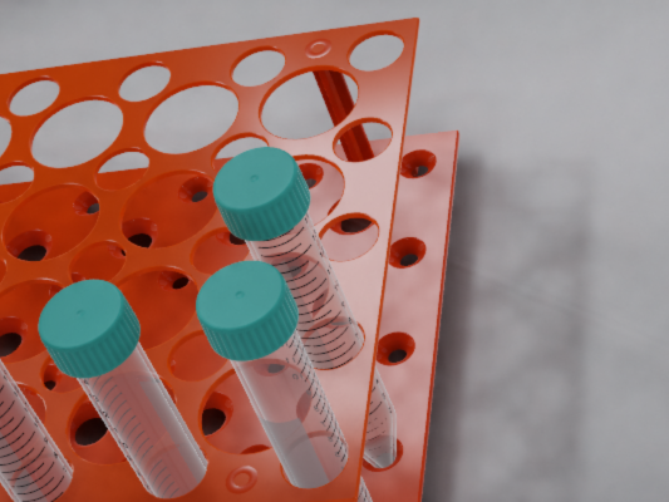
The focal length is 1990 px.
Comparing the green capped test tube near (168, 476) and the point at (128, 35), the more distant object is the point at (128, 35).
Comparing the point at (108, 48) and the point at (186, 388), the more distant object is the point at (108, 48).
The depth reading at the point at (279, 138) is 0.567 metres.
